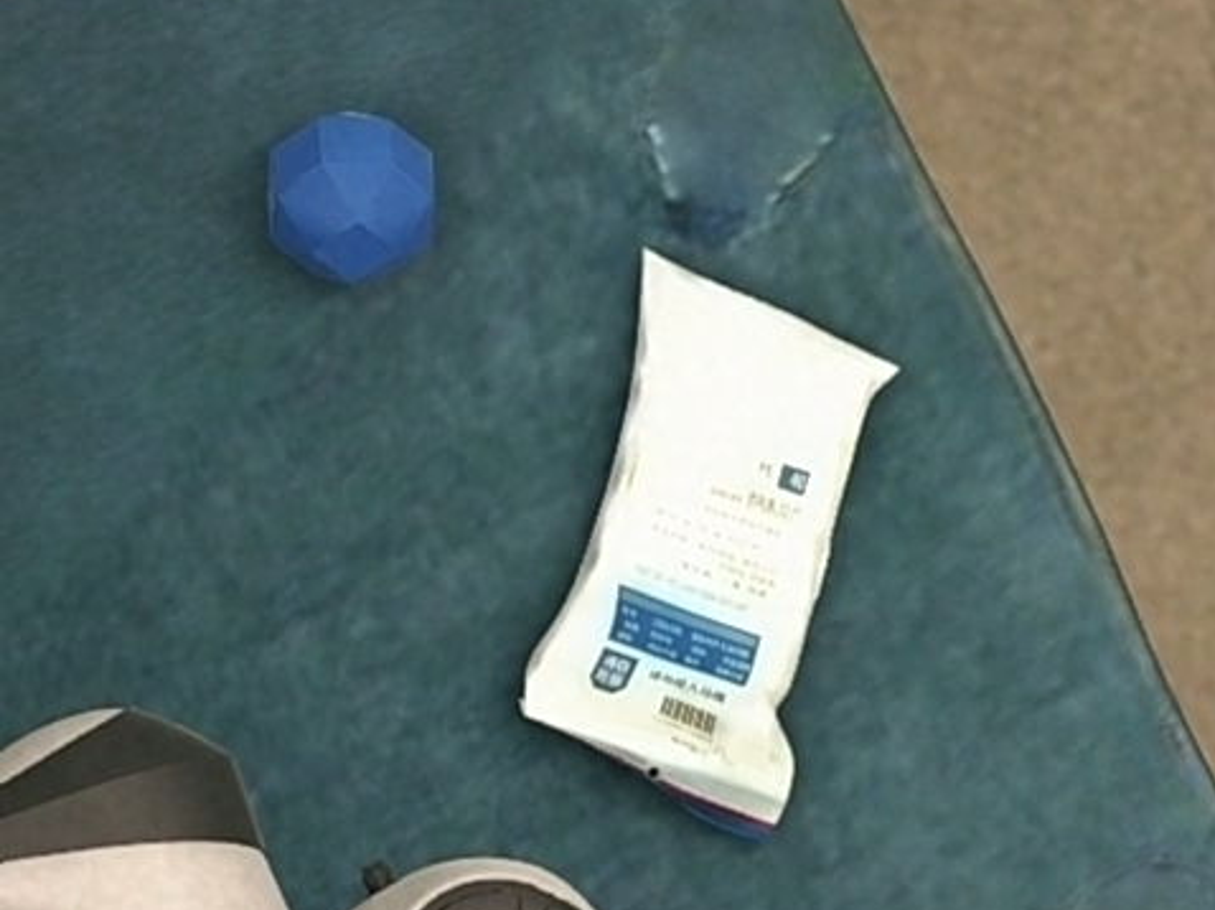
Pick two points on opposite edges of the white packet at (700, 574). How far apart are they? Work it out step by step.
Physical size ≈ 20.3 cm
Edges: (644, 777), (775, 309)
Apparent size = √((775 - 644)² + (777 - 309)²) = 486 px
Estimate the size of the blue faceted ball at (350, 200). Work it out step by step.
Physical size ≈ 6.9 cm
Edges: (350, 111), (350, 284)
Apparent size = 284 - 111 = 173 px
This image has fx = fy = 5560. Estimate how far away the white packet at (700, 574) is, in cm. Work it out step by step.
Distance = focal length · physical size / apparent size = 5560 · 20.3 / 486 = 232.2 cm
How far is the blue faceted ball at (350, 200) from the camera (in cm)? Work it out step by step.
Distance = focal length · physical size / apparent size = 5560 · 6.9 / 173 = 221.8 cm
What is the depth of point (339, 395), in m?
2.282
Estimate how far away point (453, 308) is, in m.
2.294
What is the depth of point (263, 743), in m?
2.265
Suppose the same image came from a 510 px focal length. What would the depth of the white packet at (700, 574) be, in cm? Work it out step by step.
Distance = focal length · physical size / apparent size = 510 · 20.3 / 486 = 21.3 cm
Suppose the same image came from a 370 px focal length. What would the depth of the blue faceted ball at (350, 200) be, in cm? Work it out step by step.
Distance = focal length · physical size / apparent size = 370 · 6.9 / 173 = 14.8 cm
